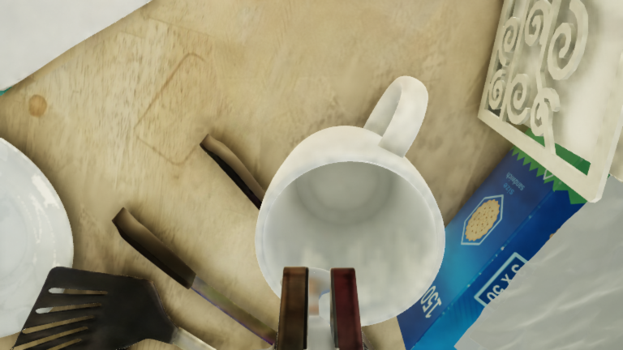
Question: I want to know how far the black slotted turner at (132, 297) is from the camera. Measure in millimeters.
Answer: around 397 millimetres

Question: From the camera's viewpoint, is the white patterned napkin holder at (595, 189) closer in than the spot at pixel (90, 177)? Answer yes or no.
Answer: yes

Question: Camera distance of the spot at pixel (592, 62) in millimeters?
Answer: around 236 millimetres

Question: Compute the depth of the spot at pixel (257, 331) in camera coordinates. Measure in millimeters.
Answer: around 392 millimetres

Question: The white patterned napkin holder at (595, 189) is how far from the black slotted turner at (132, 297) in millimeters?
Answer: around 319 millimetres

